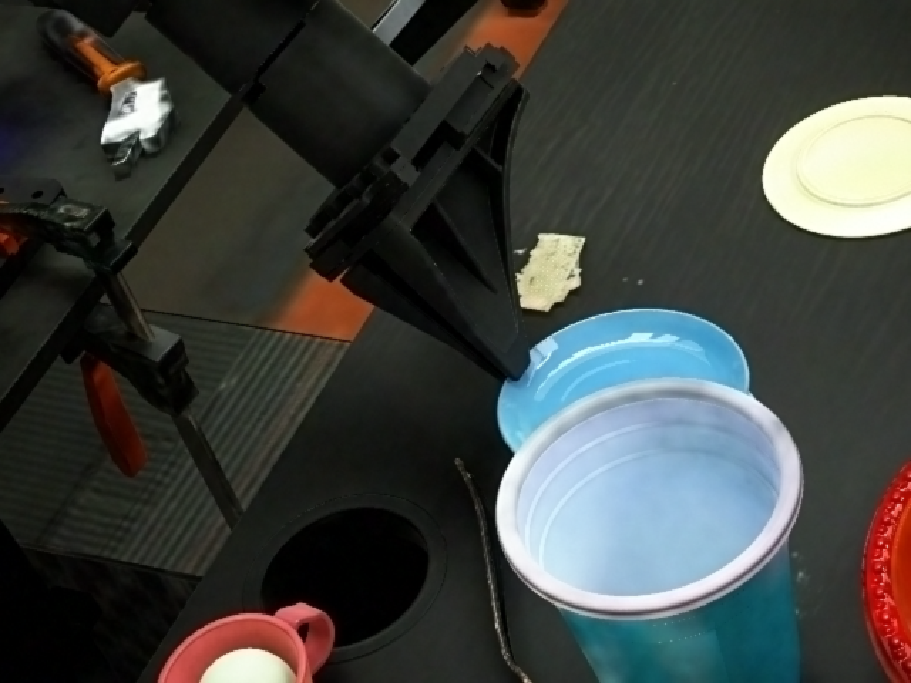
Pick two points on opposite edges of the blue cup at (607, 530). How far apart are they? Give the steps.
True span ≈ 9.4 cm
Edge pixels: (497, 530), (791, 530)
Apparent span = 791 - 497 = 294 px
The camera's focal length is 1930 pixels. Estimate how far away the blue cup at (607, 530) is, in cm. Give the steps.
Distance = focal length * true span / apparent span = 1930 * 9.4 / 294 = 61.7 cm
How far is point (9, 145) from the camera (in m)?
1.063
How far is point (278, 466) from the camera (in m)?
0.844
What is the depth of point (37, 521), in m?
1.975
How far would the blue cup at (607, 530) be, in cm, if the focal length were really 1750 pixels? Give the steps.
Distance = focal length * true span / apparent span = 1750 * 9.4 / 294 = 56.0 cm
